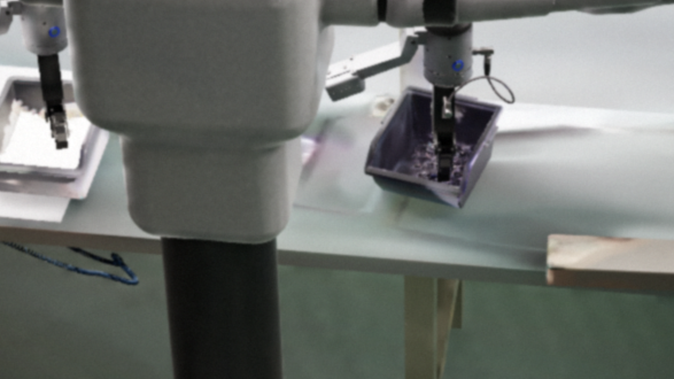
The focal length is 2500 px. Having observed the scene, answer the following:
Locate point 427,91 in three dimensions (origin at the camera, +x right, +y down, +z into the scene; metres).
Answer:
(0.111, -0.120, 3.064)

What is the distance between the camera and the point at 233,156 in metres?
2.628

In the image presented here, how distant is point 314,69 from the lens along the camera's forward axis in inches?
100.46

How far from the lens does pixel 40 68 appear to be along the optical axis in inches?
116.57

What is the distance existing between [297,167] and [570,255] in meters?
0.361

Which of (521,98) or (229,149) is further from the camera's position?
(521,98)

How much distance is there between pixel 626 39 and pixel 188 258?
0.802 meters

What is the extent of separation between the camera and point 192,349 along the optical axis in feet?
9.314

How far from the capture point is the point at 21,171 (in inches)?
117.95

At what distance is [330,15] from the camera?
8.338 feet

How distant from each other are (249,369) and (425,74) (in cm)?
40.1

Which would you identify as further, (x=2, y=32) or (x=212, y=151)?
(x=2, y=32)

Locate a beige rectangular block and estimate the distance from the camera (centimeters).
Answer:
(571,267), 288.1 centimeters

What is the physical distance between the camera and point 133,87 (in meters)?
2.559

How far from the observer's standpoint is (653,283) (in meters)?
2.879

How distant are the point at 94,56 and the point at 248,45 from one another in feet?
0.534

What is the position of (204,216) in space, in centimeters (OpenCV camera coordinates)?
(-14.2, 2.9, 268.9)

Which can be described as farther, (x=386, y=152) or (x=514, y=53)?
(x=514, y=53)
